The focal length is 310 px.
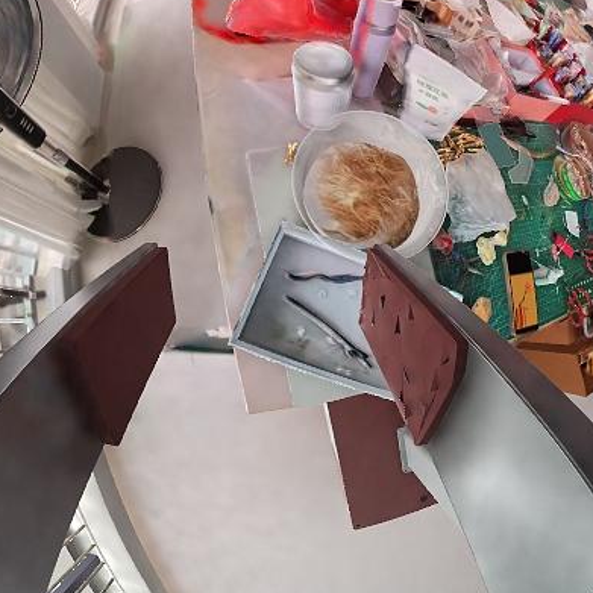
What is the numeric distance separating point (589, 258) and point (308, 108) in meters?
0.721

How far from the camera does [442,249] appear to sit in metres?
0.491

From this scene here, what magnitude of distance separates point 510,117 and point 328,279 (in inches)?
22.98

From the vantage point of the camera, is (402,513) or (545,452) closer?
(545,452)

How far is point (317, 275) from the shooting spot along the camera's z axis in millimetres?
490

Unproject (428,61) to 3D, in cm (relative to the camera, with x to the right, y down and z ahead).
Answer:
(21.5, -36.2, 36.0)

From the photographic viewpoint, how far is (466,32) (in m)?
0.482

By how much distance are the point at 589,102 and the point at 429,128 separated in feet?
2.074

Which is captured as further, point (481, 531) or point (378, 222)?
point (378, 222)

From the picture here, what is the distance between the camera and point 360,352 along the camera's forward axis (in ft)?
1.591

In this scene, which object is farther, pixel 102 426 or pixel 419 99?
pixel 419 99

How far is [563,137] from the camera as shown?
51.9cm

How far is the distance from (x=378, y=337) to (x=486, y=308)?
51.2 cm

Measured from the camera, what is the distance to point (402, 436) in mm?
892

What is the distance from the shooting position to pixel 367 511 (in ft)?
2.907

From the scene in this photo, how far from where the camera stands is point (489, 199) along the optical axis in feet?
1.575

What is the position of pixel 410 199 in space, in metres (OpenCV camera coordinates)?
(0.187, -0.154, 0.466)
